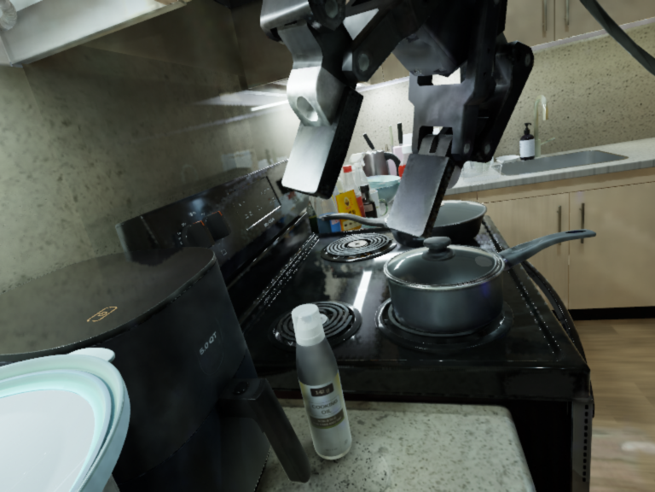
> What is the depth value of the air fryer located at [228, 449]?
39.8cm
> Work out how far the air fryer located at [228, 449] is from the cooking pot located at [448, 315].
36.9cm
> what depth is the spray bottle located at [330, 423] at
46.5cm
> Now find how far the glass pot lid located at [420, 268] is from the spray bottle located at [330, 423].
28.3cm
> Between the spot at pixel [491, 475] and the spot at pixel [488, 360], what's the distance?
15.6cm
